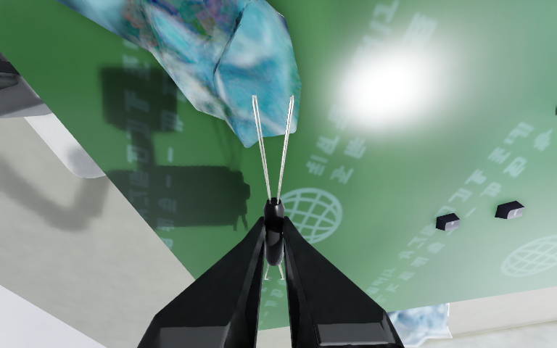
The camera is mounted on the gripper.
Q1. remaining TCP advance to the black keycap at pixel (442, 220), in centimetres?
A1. Around 4.7 centimetres

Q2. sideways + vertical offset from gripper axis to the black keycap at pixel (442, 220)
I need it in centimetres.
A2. Right 18.4 centimetres, down 4.3 centimetres

